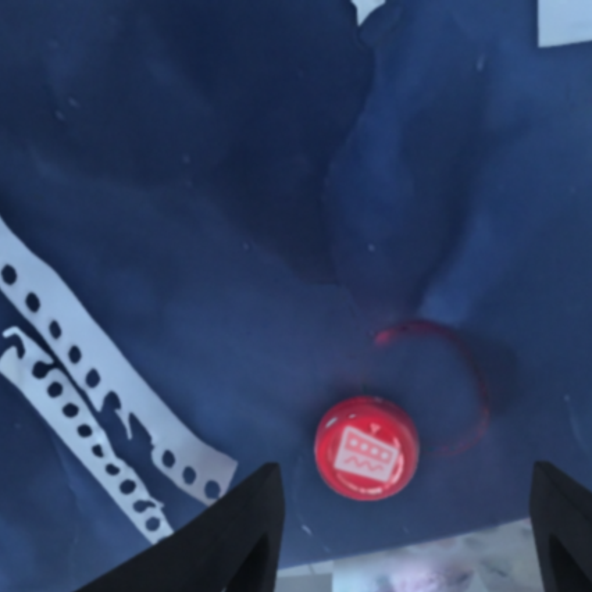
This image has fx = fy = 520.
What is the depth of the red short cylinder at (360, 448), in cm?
17.5
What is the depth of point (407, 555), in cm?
49.9
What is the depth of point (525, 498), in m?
0.20
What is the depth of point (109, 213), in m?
0.16
